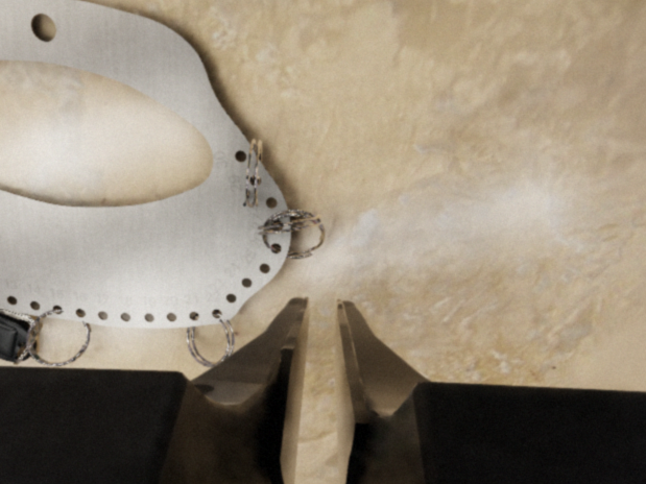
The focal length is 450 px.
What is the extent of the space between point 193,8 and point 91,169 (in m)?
0.069

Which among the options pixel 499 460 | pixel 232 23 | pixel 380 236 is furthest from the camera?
pixel 380 236

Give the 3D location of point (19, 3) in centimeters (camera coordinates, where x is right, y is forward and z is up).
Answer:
(-9.7, 14.3, 7.6)

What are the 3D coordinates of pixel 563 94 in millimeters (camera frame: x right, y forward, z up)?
(81, 151, 50)

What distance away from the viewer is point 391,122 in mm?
156

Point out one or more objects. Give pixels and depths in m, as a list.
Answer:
- metal key holder plate (189, 247): 0.170 m

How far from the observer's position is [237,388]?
7.3cm

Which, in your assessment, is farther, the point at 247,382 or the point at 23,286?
the point at 23,286

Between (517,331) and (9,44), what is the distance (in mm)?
214

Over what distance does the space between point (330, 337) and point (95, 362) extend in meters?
0.105

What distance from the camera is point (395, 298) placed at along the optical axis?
181 mm

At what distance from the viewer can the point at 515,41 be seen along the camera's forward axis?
145 mm

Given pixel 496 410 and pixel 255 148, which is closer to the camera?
pixel 496 410

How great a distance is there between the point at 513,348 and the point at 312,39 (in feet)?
0.478

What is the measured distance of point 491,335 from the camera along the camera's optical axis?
0.609 feet

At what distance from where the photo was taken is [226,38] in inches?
5.82

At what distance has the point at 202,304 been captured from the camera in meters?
0.178

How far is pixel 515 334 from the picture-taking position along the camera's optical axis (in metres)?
0.185
